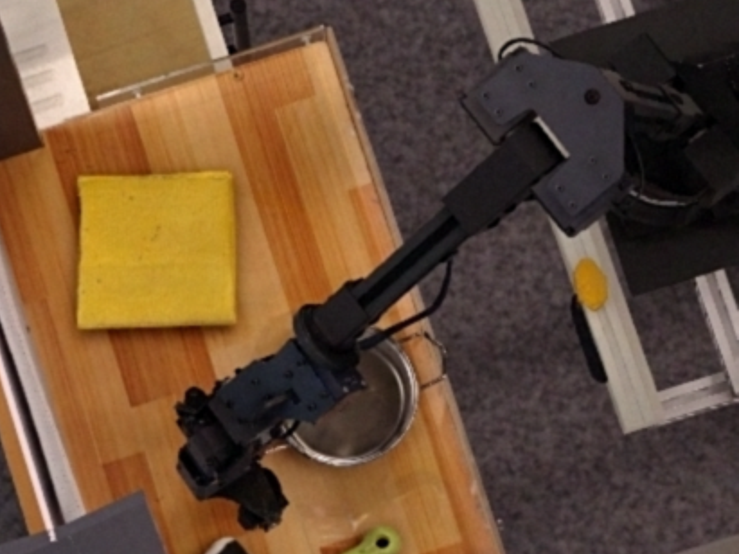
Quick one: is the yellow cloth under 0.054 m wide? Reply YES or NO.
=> NO.
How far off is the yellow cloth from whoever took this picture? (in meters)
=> ~2.33 m.
